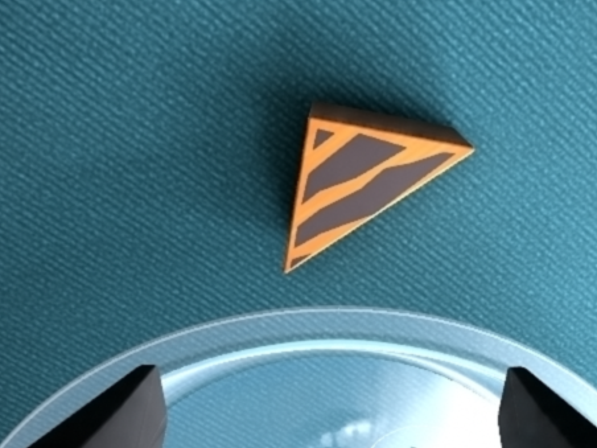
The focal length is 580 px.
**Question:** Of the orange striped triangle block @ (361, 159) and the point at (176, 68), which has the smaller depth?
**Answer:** orange striped triangle block @ (361, 159)

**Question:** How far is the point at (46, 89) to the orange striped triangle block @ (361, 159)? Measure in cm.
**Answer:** 8.8

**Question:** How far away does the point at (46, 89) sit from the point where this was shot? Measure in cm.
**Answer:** 17.0

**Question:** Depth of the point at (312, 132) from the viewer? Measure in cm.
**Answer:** 14.2

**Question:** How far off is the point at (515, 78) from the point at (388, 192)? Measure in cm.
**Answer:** 5.3

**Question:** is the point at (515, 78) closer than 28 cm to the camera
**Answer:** yes

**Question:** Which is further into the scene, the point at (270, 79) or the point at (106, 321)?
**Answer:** point at (106, 321)

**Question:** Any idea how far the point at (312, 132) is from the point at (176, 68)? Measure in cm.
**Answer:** 4.7

